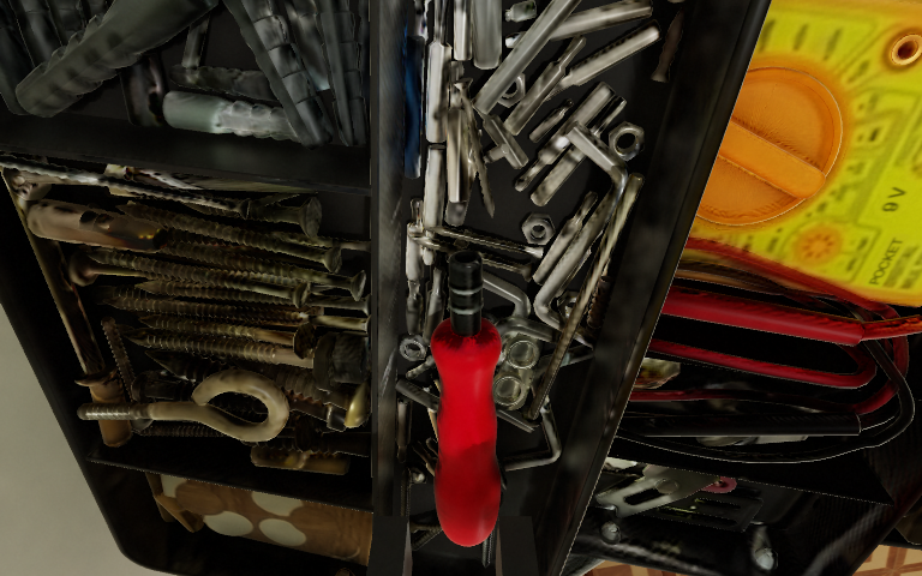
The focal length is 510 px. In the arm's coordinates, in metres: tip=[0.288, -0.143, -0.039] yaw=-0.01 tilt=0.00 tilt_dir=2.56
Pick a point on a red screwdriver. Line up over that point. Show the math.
Red screwdriver: at (461, 520)
Spot straight below the gripper: (454, 455)
Offset right in the image ≈ 0.002 m
Offset up in the image ≈ -0.024 m
Image right, in the arm's axes = (cos(yaw), sin(yaw)) = (cos(-0.01), sin(-0.01)) = (1.000, -0.010)
Image up, in the arm's axes = (-sin(yaw), cos(yaw)) = (0.010, 1.000)
Move = offset right * image right + offset up * image up = 0.002 * (1.000, -0.010) + (-0.024) * (0.010, 1.000) = (0.002, -0.024) m
Goal = tip + move = (0.288, -0.143) + (0.002, -0.024) = (0.290, -0.167) m
Distance to move = sqrt(0.002^2 + (-0.024)^2) = 0.024 m
Lined up to begin with (within 0.02 m)? 0.024 >= 0.02, so no
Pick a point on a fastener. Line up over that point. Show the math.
Fastener: at (335, 349)
Spot straight below the gripper: (454, 455)
Offset right in the image ≈ -0.029 m
Offset up in the image ≈ 0.027 m
Image right, in the arm's axes = (cos(yaw), sin(yaw)) = (cos(-0.01), sin(-0.01)) = (1.000, -0.010)
Image up, in the arm's axes = (-sin(yaw), cos(yaw)) = (0.010, 1.000)
Move = offset right * image right + offset up * image up = -0.029 * (1.000, -0.010) + 0.027 * (0.010, 1.000) = (-0.029, 0.027) m
Goal = tip + move = (0.288, -0.143) + (-0.029, 0.027) = (0.259, -0.116) m
Distance to move = sqrt((-0.029)^2 + 0.027^2) = 0.040 m
Lined up to begin with (within 0.02 m)? 0.040 >= 0.02, so no
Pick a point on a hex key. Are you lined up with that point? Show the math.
Hex key: at (614, 162)
Spot straight below the gripper: (454, 455)
Offset right in the image ≈ 0.032 m
Offset up in the image ≈ 0.073 m
Image right, in the arm's axes = (cos(yaw), sin(yaw)) = (cos(-0.01), sin(-0.01)) = (1.000, -0.010)
Image up, in the arm's axes = (-sin(yaw), cos(yaw)) = (0.010, 1.000)
Move = offset right * image right + offset up * image up = 0.032 * (1.000, -0.010) + 0.073 * (0.010, 1.000) = (0.033, 0.073) m
Goal = tip + move = (0.288, -0.143) + (0.033, 0.073) = (0.321, -0.070) m
Distance to move = sqrt(0.033^2 + 0.073^2) = 0.080 m
Lined up (within 0.02 m)? 0.080 >= 0.02, so no
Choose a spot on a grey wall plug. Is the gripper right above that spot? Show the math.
Grey wall plug: at (144, 23)
Spot straight below the gripper: (454, 455)
Offset right in the image ≈ -0.056 m
Offset up in the image ≈ 0.097 m
Image right, in the arm's axes = (cos(yaw), sin(yaw)) = (cos(-0.01), sin(-0.01)) = (1.000, -0.010)
Image up, in the arm's axes = (-sin(yaw), cos(yaw)) = (0.010, 1.000)
Move = offset right * image right + offset up * image up = -0.056 * (1.000, -0.010) + 0.097 * (0.010, 1.000) = (-0.055, 0.098) m
Goal = tip + move = (0.288, -0.143) + (-0.055, 0.098) = (0.233, -0.045) m
Distance to move = sqrt((-0.055)^2 + 0.098^2) = 0.112 m
Lined up (within 0.02 m)? 0.112 >= 0.02, so no
